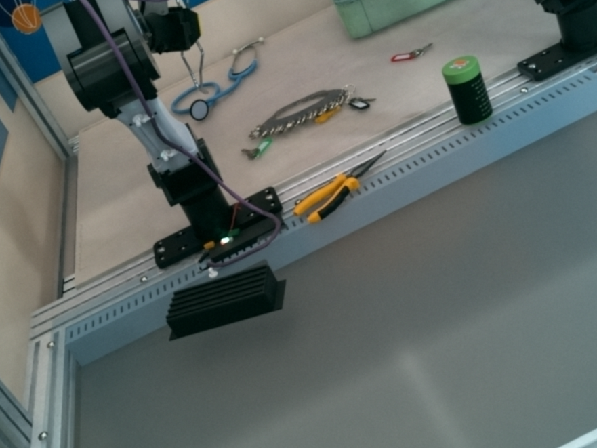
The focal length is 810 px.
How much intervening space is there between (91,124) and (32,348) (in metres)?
0.856

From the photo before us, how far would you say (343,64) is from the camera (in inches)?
60.78

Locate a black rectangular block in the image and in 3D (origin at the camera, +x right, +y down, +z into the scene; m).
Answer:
(219,294), at (-0.096, 0.086, 0.994)

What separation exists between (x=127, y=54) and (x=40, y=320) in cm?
50.1

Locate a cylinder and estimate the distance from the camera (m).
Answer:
(460, 86), 1.111 m

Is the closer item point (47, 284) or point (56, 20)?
point (56, 20)

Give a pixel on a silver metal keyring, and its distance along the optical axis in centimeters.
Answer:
[300, 114], 140.8 centimeters

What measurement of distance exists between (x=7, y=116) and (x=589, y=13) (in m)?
1.124

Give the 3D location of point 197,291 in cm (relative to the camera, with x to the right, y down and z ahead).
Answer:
(-12.6, 8.5, 102.0)

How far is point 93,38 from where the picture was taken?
0.938m

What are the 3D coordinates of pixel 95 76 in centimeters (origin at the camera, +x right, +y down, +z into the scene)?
(-21.8, -15.8, 88.4)

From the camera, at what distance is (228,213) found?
1.169 metres

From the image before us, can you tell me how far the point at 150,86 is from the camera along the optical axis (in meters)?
0.919

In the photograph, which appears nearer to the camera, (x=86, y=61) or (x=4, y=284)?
(x=86, y=61)

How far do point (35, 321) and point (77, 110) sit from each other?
0.785 meters

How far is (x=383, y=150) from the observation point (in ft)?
3.949

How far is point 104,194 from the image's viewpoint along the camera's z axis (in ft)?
4.926

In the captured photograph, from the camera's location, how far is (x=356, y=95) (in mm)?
1407

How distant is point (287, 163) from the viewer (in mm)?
1301

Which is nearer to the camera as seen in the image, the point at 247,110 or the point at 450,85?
the point at 450,85

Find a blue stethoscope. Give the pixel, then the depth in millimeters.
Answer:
(201, 109), 1595 millimeters
